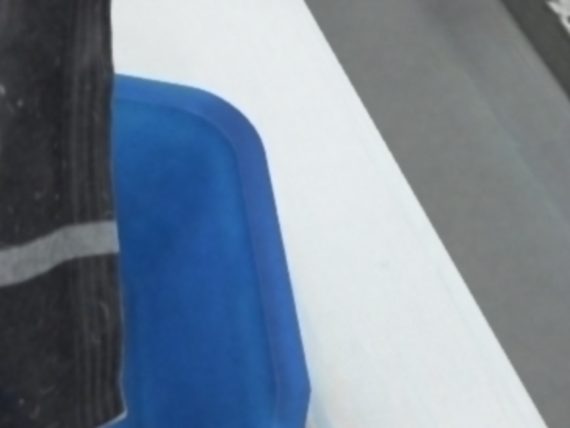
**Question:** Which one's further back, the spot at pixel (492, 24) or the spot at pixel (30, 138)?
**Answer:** The spot at pixel (492, 24)

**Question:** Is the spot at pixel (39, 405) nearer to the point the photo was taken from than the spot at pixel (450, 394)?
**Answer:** Yes

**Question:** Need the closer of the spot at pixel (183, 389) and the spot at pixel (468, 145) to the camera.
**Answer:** The spot at pixel (183, 389)

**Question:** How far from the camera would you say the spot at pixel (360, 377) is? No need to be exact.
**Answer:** 16 inches

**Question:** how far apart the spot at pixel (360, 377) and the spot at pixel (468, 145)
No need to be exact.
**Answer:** 52 inches

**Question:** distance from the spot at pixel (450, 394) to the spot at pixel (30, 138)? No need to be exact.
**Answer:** 11 inches

